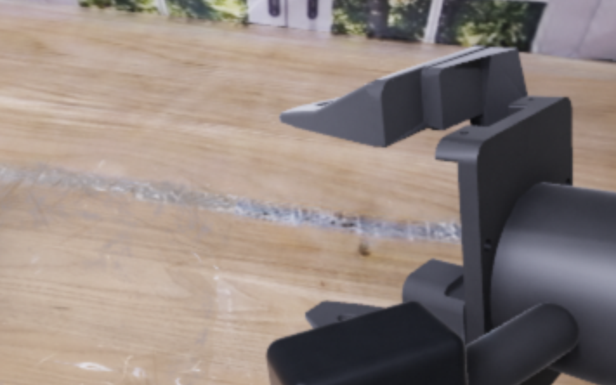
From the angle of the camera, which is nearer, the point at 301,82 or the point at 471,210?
the point at 471,210

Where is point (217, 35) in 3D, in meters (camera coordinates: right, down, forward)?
(-0.113, -0.197, 0.784)

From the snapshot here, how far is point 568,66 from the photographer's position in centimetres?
75.1

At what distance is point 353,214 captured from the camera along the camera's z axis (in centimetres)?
63.7

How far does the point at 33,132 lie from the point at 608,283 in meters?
0.656

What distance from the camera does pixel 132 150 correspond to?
68.2 cm

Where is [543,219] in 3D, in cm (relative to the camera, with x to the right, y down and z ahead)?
(6.8, 0.7, 19.0)

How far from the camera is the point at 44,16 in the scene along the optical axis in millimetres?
806

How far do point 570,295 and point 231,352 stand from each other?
1.370ft

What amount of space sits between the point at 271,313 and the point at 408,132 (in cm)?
40.2

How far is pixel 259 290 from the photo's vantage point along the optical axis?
590mm

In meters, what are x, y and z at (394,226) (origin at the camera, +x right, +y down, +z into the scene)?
(0.083, 0.032, 0.630)

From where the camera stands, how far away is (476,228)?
0.184 meters

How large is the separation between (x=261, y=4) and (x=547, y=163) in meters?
0.605

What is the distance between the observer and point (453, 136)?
0.186m

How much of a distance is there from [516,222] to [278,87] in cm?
56.3

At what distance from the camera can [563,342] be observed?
17.3 cm

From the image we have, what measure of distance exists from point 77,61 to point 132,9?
0.107 m

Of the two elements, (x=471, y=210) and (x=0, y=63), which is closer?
(x=471, y=210)

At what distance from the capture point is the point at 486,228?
0.186 metres
